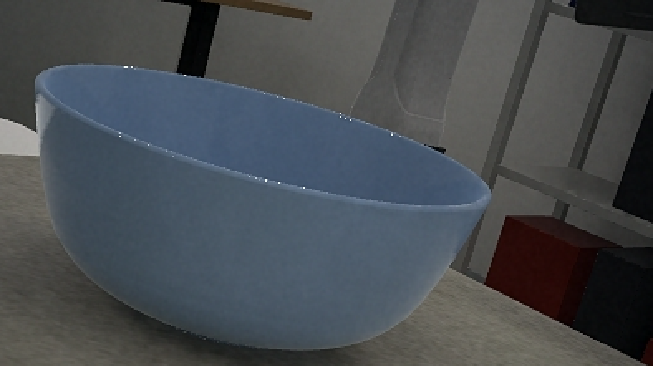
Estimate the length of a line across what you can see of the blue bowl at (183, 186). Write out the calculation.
Actual size ≈ 16.6 cm
Edge pixels: (41, 167), (447, 268)
Size in the image = √((447 - 41)² + (268 - 167)²) = 418 px
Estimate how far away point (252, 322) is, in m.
0.439
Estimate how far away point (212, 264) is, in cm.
42.3
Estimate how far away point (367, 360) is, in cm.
50.8
